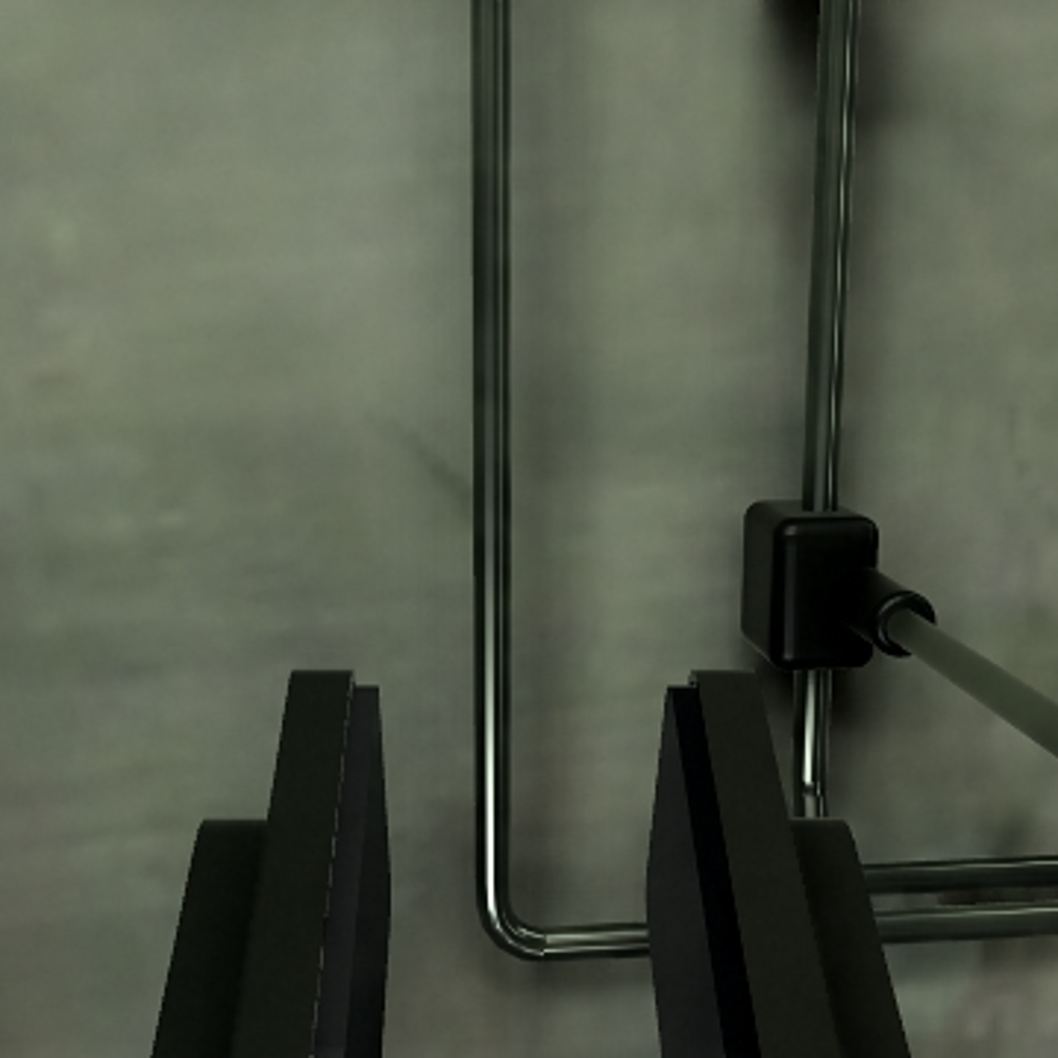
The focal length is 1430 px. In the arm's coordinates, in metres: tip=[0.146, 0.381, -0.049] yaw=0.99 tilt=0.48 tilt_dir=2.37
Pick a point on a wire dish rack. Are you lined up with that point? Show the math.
Wire dish rack: at (818, 542)
Where the gripper would land: (506, 744)
Gap right in the image ~ 0.032 m
Gap up in the image ~ 0.019 m
Image right, in the arm's axes = (cos(yaw), sin(yaw)) = (cos(0.99), sin(0.99)) = (0.549, 0.836)
Image up, in the arm's axes = (-sin(yaw), cos(yaw)) = (-0.836, 0.549)
Move = gap right * image right + gap up * image up = 0.032 * (0.549, 0.836) + 0.019 * (-0.836, 0.549) = (0.002, 0.037) m
New position = tip + move = (0.146, 0.381) + (0.002, 0.037) = (0.148, 0.418) m
Length of the move = sqrt(0.002**2 + 0.037**2) = 0.037 m
Lined up (within 0.02 m)? 0.037 >= 0.02, so no
